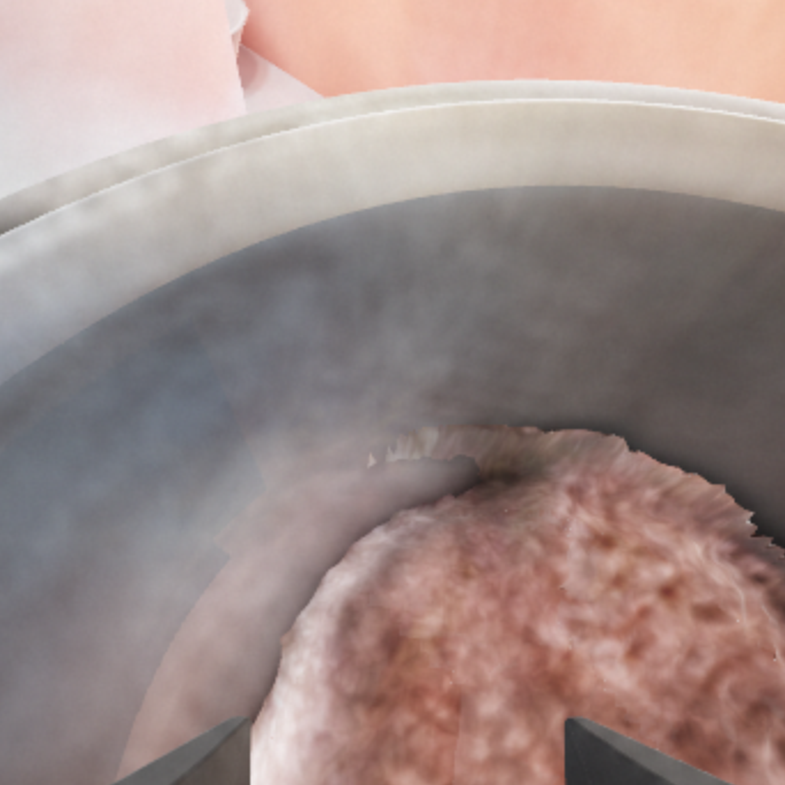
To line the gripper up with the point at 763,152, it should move 6.2 cm to the right and 9.5 cm up.
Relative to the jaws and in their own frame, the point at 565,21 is 10.9 cm to the right, 29.0 cm up and 18.9 cm forward.
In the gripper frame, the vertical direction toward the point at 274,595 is down.
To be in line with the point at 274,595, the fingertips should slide 4.1 cm to the left.
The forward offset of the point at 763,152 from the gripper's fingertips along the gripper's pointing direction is 1.0 cm.
